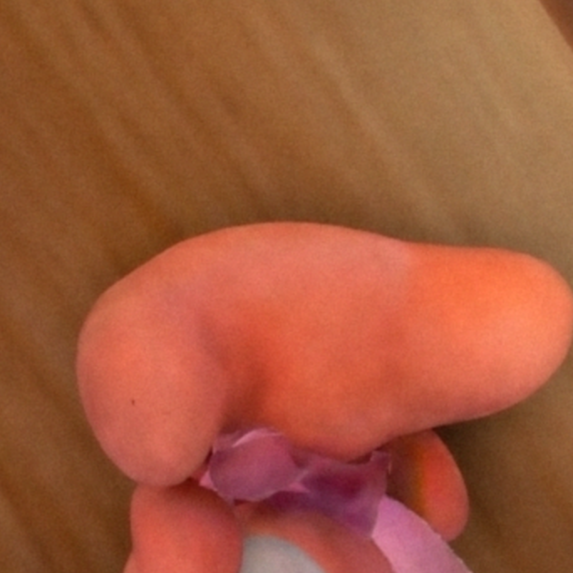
1. What's the distance to point (116, 299) from the camera position?
Looks like 2.9 inches.
2. What's the distance to the pink plush toy at (190, 372) from the camera position?
Looks like 2.7 inches.
3. What's the distance to point (108, 2) from the camera position?
Looks like 4.3 inches.
4. What's the distance to point (570, 542) from the camera position?
Looks like 4.4 inches.
5. What's the distance to point (478, 553) from the camera position?
Looks like 4.4 inches.
6. What's the distance to point (352, 332) from the camera position?
Looks like 3.2 inches.
